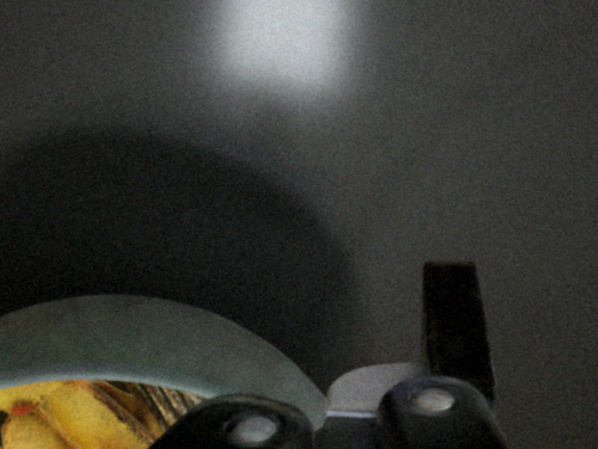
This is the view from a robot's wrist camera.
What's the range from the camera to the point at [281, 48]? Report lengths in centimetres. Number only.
31.4
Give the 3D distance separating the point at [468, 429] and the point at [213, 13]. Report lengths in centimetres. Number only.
21.1
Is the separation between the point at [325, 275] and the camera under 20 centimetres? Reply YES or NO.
NO
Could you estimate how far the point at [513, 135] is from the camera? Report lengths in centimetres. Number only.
32.7
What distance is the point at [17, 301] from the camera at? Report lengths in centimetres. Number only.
35.3
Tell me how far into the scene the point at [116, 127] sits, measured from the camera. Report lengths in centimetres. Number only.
32.6
